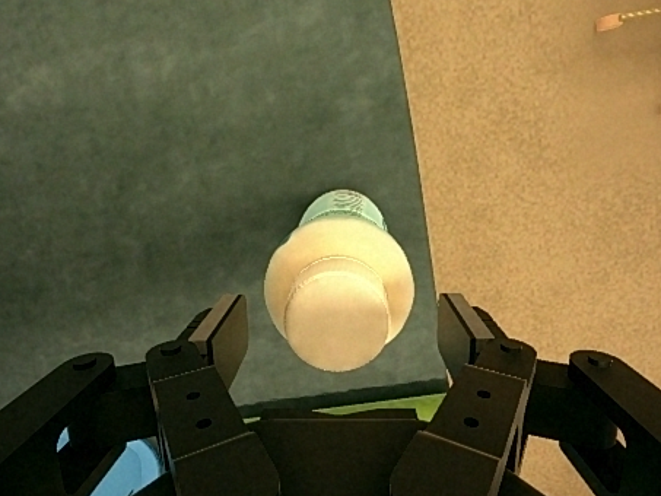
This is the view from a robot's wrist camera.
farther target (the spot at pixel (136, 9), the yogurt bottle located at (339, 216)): spot at pixel (136, 9)
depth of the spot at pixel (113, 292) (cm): 33.6
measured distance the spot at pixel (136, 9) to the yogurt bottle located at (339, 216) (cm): 22.7
